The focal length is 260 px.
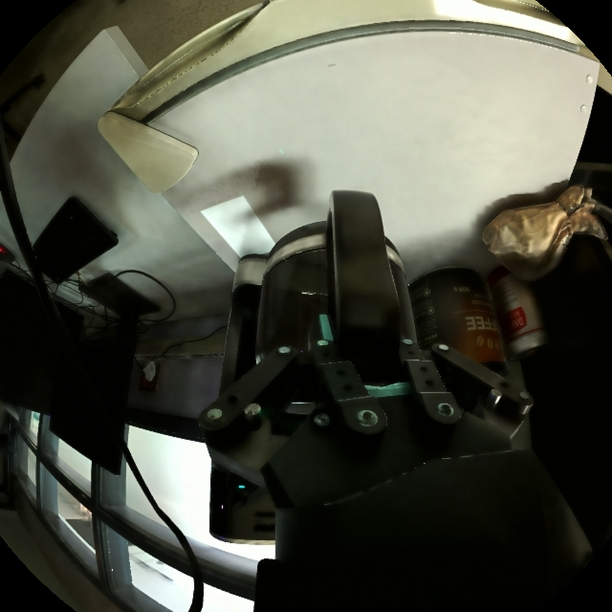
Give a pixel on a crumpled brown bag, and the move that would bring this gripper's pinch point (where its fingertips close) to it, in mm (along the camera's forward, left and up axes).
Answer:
[537,248], offset (49, -242, 82)

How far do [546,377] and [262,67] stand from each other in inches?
22.40

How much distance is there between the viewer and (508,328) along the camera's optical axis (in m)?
0.32

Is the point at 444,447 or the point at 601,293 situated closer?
the point at 444,447

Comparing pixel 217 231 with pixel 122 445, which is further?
pixel 217 231

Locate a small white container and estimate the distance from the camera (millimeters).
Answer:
(522, 305), 300 millimeters

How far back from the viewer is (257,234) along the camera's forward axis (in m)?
0.32

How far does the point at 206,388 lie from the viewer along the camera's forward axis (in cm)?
76.7

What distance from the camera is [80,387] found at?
1.782 feet

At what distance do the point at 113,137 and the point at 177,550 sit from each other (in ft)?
3.56

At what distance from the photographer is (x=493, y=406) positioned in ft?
0.28

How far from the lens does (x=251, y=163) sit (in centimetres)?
22.3

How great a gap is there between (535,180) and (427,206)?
14.4 centimetres

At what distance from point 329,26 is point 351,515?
0.24 meters

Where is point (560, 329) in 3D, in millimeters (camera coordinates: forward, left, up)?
(269, -391, -36)

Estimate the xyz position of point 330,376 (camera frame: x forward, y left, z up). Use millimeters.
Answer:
(91, -9, -25)

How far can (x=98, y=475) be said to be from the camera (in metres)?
0.74

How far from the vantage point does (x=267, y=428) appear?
0.09 meters

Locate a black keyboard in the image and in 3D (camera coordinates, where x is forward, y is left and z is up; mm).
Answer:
[74, 245], at (454, 564, 148)

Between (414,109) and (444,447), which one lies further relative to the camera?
(414,109)
